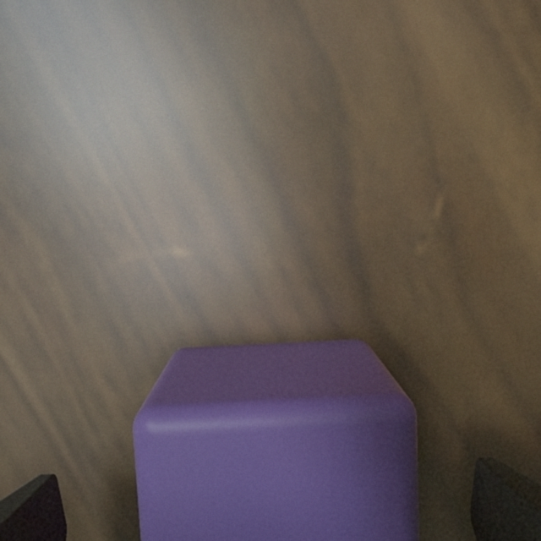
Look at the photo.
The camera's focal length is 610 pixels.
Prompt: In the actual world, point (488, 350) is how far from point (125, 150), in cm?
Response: 8.6 centimetres.

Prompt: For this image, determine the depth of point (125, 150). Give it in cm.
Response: 12.3 centimetres.

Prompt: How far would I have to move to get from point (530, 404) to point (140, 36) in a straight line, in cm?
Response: 11.1 centimetres.

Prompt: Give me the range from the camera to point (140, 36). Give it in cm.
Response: 12.0 centimetres.

